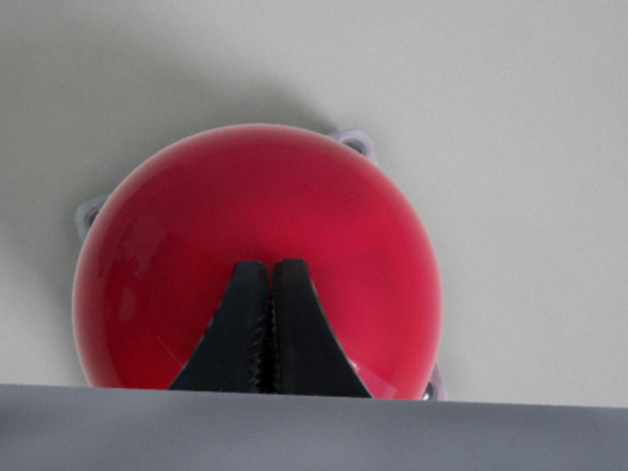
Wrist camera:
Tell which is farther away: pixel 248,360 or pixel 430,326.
Pixel 430,326.

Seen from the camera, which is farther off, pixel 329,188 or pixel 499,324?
Pixel 499,324.

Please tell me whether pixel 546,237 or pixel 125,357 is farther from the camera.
Pixel 546,237.

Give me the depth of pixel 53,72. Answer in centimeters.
24.8 centimetres.

